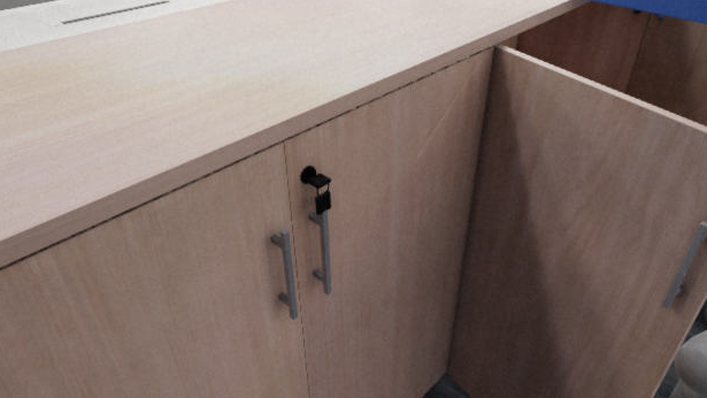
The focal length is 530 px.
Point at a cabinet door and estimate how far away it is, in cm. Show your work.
Location: (559, 347)
Opposite edges: (469, 217), (686, 334)
Size in the image = √((686 - 469)² + (334 - 217)²) = 247 px
Physical size ≈ 42.2 cm
Depth = focal length · physical size / size in the image = 530 · 42.2 / 247 = 90.6 cm
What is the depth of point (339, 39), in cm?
77.7
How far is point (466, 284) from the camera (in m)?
1.137
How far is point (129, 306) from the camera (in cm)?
51.4
